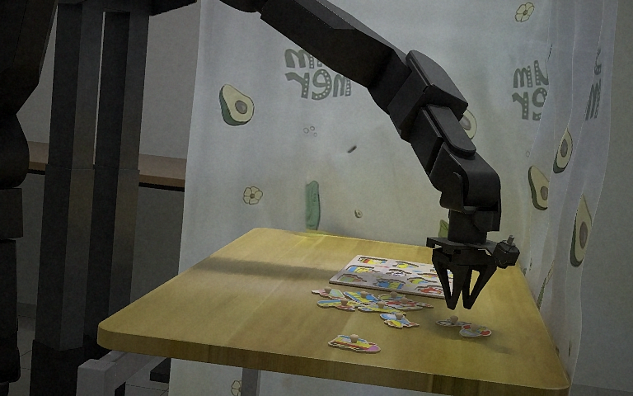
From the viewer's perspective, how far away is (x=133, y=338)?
110.6 centimetres

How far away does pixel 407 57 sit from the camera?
1510 mm

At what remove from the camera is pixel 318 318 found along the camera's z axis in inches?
50.04

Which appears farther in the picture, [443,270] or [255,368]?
[443,270]

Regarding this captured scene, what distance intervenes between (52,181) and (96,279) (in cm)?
19.7

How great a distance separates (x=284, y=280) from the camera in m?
1.507

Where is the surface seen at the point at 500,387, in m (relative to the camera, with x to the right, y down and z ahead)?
(0.221, 0.227, 1.058)

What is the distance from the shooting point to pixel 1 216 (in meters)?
1.343

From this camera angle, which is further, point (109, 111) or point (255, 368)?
point (109, 111)

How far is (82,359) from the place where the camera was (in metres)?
1.510

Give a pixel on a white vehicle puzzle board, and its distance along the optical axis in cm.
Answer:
(376, 280), 156.1 cm

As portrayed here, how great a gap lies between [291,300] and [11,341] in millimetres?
443

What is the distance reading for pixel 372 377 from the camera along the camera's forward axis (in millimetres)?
1075

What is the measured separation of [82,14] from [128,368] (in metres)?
0.602

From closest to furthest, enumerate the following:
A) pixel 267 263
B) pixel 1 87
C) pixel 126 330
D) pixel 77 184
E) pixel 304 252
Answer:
pixel 126 330, pixel 1 87, pixel 77 184, pixel 267 263, pixel 304 252

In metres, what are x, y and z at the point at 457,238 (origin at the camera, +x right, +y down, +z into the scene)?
(0.203, 0.058, 1.275)

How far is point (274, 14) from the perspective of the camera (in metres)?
1.515

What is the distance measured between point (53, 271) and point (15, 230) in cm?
14.2
